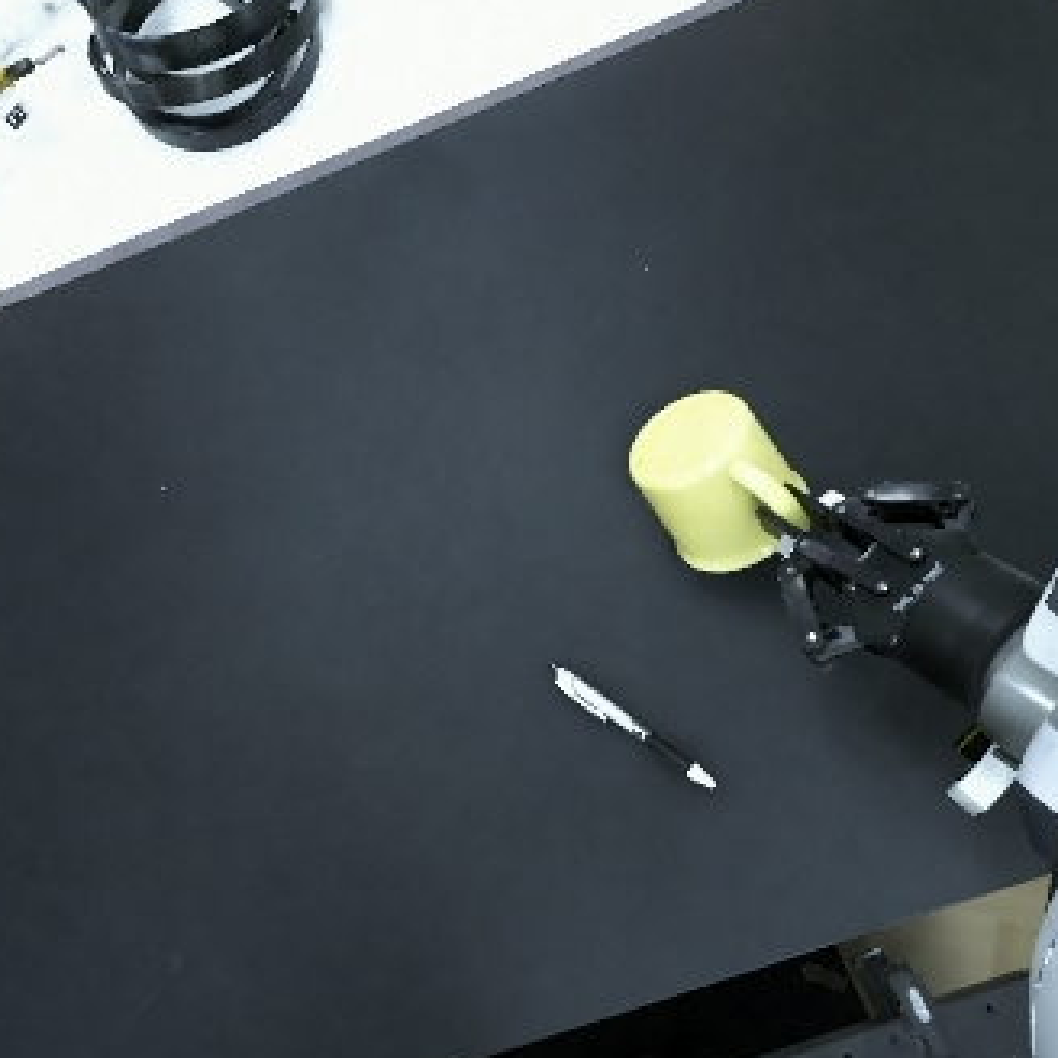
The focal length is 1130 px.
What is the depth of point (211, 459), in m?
0.91
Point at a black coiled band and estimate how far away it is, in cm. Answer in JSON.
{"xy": [246, 66], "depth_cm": 96.4}
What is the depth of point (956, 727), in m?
0.74
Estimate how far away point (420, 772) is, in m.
0.80
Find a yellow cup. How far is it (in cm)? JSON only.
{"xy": [724, 479], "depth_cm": 70.3}
